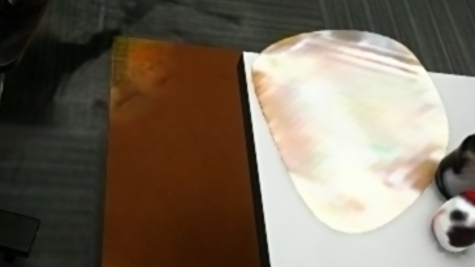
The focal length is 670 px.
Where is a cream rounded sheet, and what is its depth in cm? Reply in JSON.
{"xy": [353, 162], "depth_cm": 79.8}
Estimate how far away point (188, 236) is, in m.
1.384
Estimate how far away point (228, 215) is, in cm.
143.8
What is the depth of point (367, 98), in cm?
87.1
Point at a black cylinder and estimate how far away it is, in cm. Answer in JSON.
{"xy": [474, 168], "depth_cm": 75.6}
